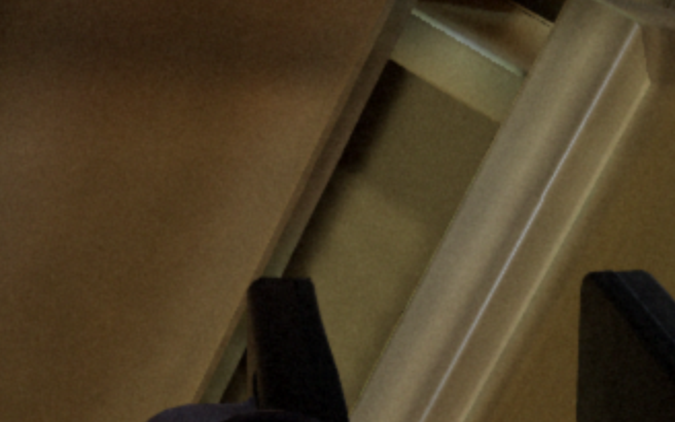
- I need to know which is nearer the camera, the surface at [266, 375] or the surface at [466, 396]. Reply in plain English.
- It looks like the surface at [266, 375] is nearer.
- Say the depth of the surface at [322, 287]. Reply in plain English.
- About 44.7 cm.
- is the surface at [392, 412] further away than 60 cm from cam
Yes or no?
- no
